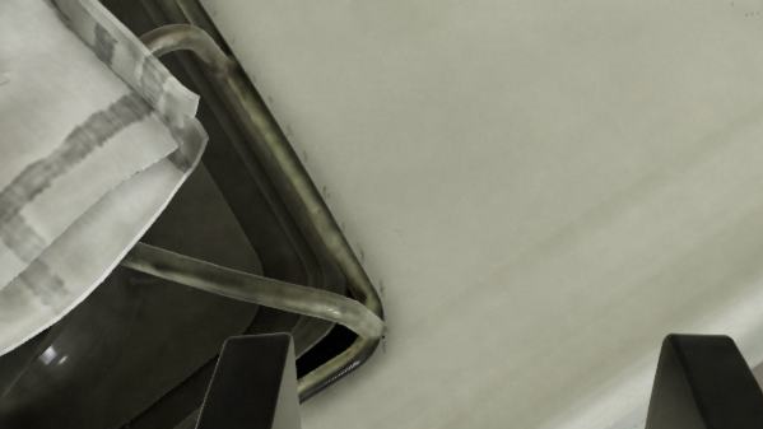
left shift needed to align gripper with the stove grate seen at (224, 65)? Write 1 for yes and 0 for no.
1

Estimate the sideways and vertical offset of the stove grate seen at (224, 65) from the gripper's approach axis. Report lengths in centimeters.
left 6.6 centimeters, then down 2.2 centimeters

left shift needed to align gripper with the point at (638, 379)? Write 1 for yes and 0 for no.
0

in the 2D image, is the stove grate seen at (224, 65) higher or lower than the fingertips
higher

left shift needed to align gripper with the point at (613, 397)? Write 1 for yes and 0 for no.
0

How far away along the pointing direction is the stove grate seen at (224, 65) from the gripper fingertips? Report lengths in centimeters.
18.4 centimeters

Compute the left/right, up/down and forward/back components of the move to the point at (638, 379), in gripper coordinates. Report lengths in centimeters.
right 5.9 centimeters, then down 8.9 centimeters, then forward 10.9 centimeters

